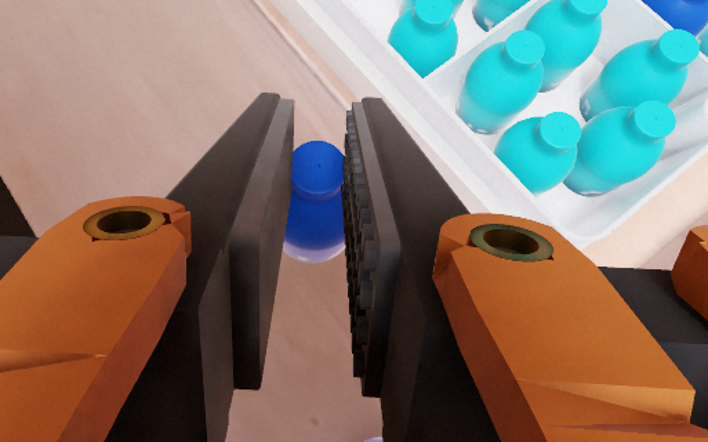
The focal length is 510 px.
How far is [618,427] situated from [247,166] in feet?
0.16

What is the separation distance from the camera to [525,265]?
3.6 centimetres

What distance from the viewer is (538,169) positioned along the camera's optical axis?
0.17 meters

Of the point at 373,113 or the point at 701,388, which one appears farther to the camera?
the point at 373,113

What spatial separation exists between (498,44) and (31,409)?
0.609ft

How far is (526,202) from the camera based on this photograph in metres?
0.17

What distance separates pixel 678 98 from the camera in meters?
0.20

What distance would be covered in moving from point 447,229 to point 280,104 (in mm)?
67

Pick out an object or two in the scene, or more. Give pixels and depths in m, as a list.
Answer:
- small teal container (483, 111): 0.190 m

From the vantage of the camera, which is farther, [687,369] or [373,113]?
[373,113]

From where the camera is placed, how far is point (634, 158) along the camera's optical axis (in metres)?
0.17

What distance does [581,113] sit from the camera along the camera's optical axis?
0.21m

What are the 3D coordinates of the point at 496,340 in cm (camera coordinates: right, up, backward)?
(0.8, -0.7, -2.9)

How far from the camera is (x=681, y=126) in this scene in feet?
0.62

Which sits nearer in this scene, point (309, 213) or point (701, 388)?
point (701, 388)

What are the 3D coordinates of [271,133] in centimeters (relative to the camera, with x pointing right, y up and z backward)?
(-1.3, 1.4, -8.1)

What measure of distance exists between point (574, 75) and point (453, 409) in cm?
21.0

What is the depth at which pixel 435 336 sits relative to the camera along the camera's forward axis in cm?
3.8
